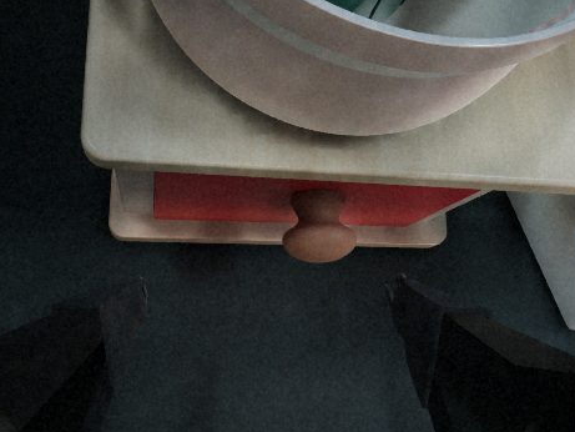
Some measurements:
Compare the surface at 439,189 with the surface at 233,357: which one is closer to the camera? The surface at 439,189
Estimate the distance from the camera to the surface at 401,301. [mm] Approximately 139 mm
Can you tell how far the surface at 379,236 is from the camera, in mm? Approximately 258 mm
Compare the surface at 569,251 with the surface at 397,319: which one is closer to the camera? The surface at 397,319
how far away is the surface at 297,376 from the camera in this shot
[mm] Approximately 246 mm
